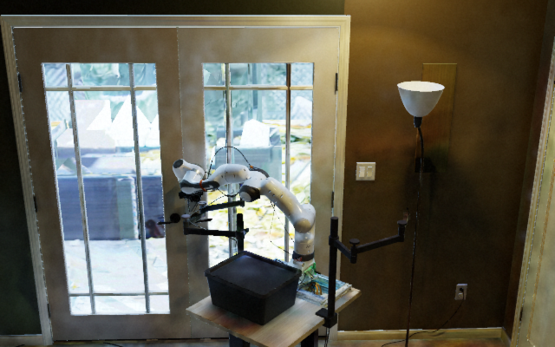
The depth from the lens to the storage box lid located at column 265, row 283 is 3.2 m.
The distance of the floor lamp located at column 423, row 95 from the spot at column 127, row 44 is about 1.7 m.
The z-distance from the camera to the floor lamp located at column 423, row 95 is 3.3 m.
